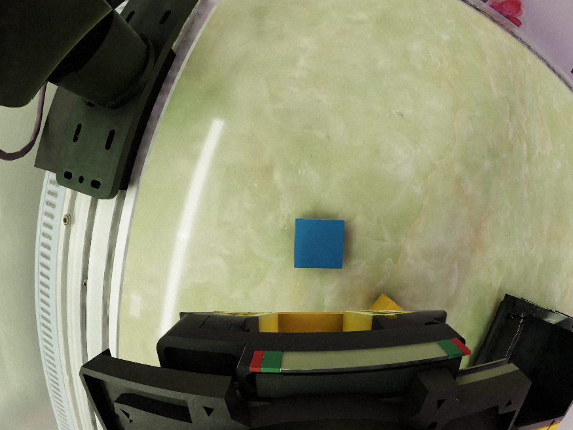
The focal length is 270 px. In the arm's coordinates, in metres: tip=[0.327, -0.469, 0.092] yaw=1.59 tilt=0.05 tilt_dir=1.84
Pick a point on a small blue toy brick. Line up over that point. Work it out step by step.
Small blue toy brick: pixel (323, 250)
Spot straight below the gripper: (303, 288)
Offset right in the image ≈ 0.012 m
Offset up in the image ≈ 0.033 m
Image right, in the arm's axes = (cos(yaw), sin(yaw)) = (cos(1.59), sin(1.59)) = (-0.019, 1.000)
Image up, in the arm's axes = (-sin(yaw), cos(yaw)) = (-1.000, -0.019)
Move = offset right × image right + offset up × image up = 0.012 × (-0.019, 1.000) + 0.033 × (-1.000, -0.019) = (-0.033, 0.011) m
Goal = tip + move = (0.327, -0.469) + (-0.033, 0.011) = (0.294, -0.458) m
Distance to move = √((-0.033)² + 0.011²) = 0.035 m
Already lined up (within 0.02 m)? 0.035 ≥ 0.02, so no
